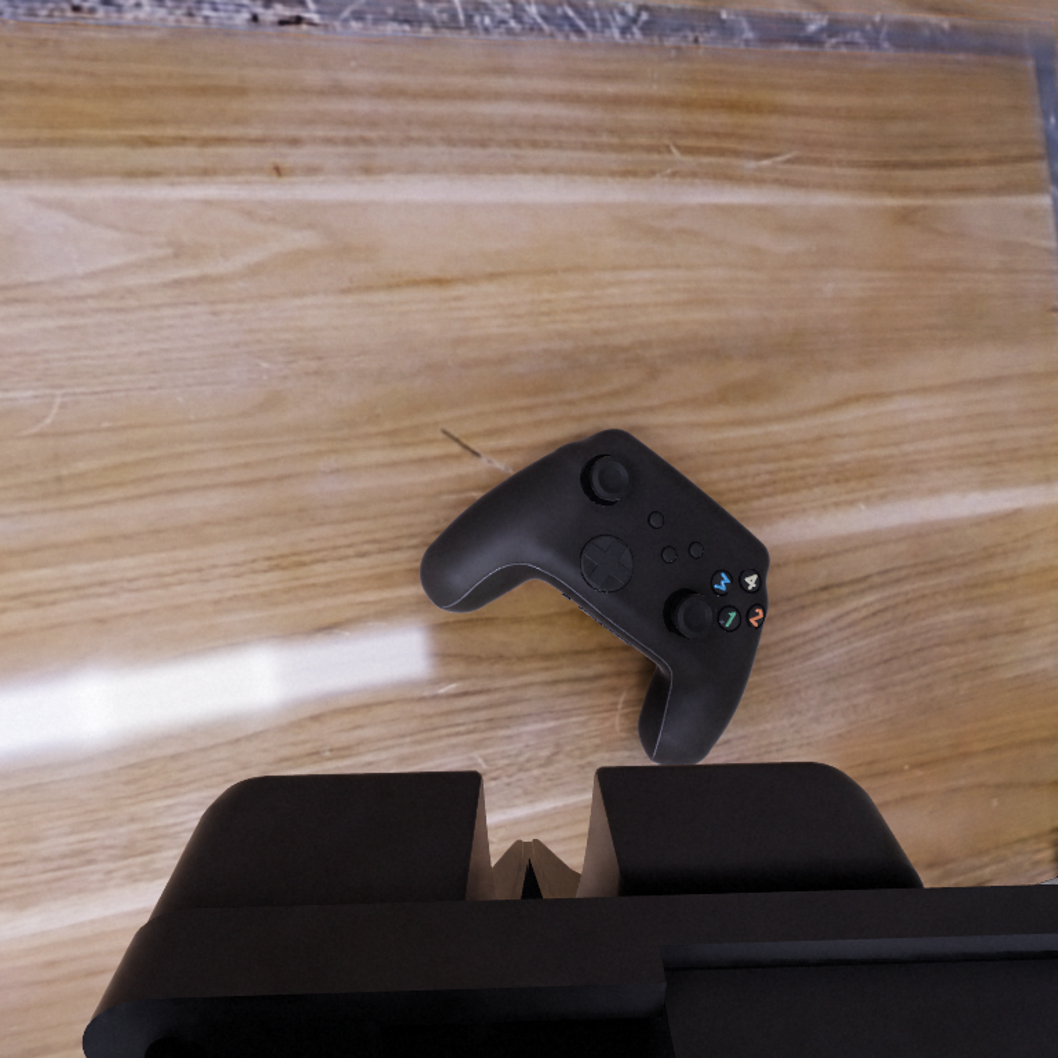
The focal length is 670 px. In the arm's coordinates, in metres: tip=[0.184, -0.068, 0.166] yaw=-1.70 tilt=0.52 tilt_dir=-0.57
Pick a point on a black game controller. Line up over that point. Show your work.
Black game controller: at (668, 568)
Where the gripper would land: (439, 705)
Error right in the picture ≈ 0.090 m
Error up in the picture ≈ 0.061 m
Picture right, in the arm's axes = (cos(yaw), sin(yaw)) = (cos(-1.70), sin(-1.70)) = (-0.129, -0.992)
Picture up, in the arm's axes = (-sin(yaw), cos(yaw)) = (0.992, -0.129)
Move = error right × picture right + error up × picture up = 0.090 × (-0.129, -0.992) + 0.061 × (0.992, -0.129) = (0.049, -0.097) m
Target = tip + move = (0.184, -0.068) + (0.049, -0.097) = (0.233, -0.165) m
Distance to move = √(0.049² + (-0.097)²) = 0.109 m
Lined up already (within 0.02 m)? 0.109 ≥ 0.02, so no
